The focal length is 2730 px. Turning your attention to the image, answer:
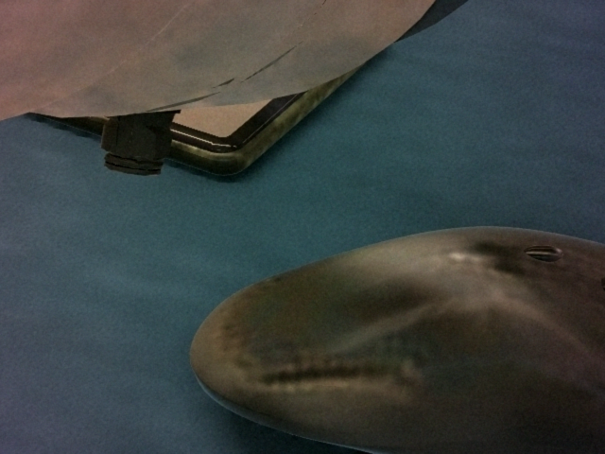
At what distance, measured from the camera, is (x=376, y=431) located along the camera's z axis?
0.555 meters

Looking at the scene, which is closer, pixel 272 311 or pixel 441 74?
pixel 272 311

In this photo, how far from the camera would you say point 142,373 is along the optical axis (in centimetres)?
60.0

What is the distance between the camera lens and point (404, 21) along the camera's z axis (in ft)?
1.222

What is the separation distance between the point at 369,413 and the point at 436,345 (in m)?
0.019

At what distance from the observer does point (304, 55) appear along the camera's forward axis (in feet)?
1.154

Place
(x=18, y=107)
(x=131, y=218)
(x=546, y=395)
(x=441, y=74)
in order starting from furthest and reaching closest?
1. (x=441, y=74)
2. (x=131, y=218)
3. (x=546, y=395)
4. (x=18, y=107)

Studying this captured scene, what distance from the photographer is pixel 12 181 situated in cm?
66.3

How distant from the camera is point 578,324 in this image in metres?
0.553

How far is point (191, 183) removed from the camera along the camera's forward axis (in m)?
0.659

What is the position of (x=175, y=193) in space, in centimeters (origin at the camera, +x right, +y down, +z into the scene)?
(-3.1, -0.8, 65.6)

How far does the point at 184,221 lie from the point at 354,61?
273 millimetres

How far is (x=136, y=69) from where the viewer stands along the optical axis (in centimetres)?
32.6

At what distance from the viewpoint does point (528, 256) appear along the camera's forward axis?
22.23 inches

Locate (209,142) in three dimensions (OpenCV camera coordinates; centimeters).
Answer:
(-2.2, -2.0, 65.8)

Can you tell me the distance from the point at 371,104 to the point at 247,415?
0.463ft

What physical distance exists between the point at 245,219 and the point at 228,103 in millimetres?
274

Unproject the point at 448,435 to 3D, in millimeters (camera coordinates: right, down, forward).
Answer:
(30, 43, 557)

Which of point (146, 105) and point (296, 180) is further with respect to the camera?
point (296, 180)

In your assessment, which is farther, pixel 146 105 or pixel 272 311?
pixel 272 311

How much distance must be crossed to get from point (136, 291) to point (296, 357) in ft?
0.242

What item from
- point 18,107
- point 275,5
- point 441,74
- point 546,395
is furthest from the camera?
point 441,74
